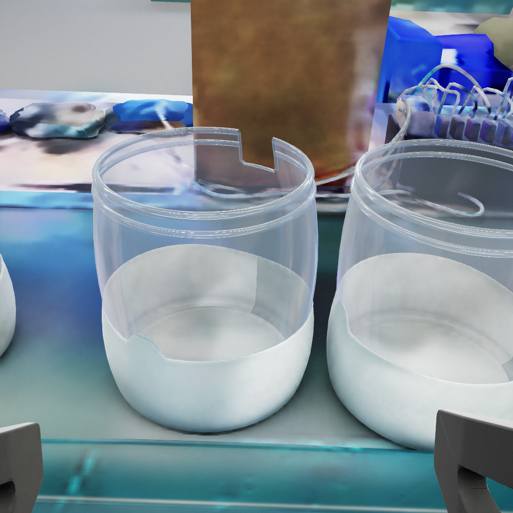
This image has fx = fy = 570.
The camera sees the plastic cup located at 165,215 at a depth of 321 mm.
Lengthwise, the plastic cup located at 165,215 comes in at around 229 mm.
From the image, the width of the plastic cup located at 165,215 is estimated at 146 mm.
